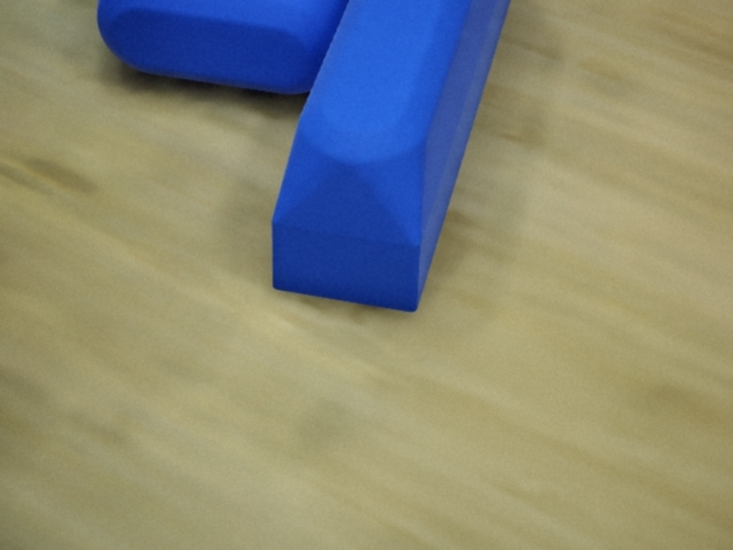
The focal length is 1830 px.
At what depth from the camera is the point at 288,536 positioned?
1.118 ft

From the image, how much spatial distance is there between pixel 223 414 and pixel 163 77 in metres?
0.117

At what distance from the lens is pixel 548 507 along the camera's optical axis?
13.69 inches

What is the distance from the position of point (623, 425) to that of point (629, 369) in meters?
0.016

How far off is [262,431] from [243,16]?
0.112m

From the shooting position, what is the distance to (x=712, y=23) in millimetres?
474

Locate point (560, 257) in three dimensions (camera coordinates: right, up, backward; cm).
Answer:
(4.3, 0.4, -40.3)

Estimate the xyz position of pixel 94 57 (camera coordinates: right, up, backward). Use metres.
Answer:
(-0.068, 0.054, -0.456)

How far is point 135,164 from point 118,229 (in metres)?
0.024

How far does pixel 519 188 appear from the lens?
421 millimetres

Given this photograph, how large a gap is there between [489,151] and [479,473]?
10.3cm

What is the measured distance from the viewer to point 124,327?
1.255ft

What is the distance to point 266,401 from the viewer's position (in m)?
0.367

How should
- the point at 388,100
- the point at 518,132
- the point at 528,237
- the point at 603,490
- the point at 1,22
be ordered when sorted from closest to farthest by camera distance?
1. the point at 603,490
2. the point at 388,100
3. the point at 528,237
4. the point at 518,132
5. the point at 1,22

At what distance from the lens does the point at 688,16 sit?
1.564 ft

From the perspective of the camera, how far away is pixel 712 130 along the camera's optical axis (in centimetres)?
44.0

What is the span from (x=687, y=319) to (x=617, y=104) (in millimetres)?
77

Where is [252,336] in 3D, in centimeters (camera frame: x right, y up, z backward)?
(-2.4, -1.3, -38.1)

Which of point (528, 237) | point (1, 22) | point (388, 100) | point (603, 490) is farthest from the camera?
point (1, 22)

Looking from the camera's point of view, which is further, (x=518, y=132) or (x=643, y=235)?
(x=518, y=132)

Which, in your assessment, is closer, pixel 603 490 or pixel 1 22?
pixel 603 490

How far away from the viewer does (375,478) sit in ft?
1.155

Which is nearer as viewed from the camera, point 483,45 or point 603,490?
point 603,490
